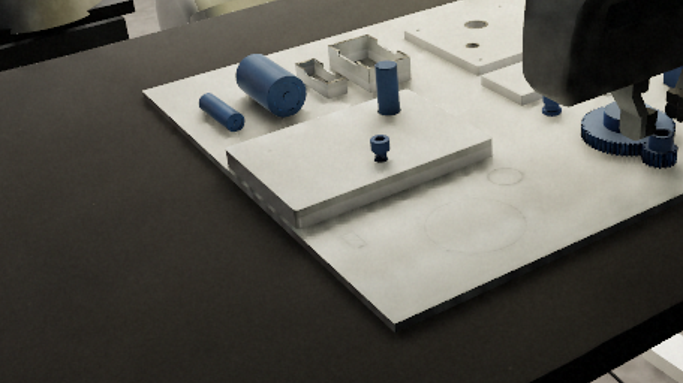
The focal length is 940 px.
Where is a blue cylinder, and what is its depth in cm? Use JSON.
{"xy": [388, 86], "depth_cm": 65.7}
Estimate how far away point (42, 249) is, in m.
0.583
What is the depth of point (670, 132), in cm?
60.2
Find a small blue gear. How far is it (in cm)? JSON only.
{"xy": [665, 157], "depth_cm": 60.0}
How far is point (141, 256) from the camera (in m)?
0.568
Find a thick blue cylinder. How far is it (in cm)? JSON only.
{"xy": [291, 97], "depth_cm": 70.3}
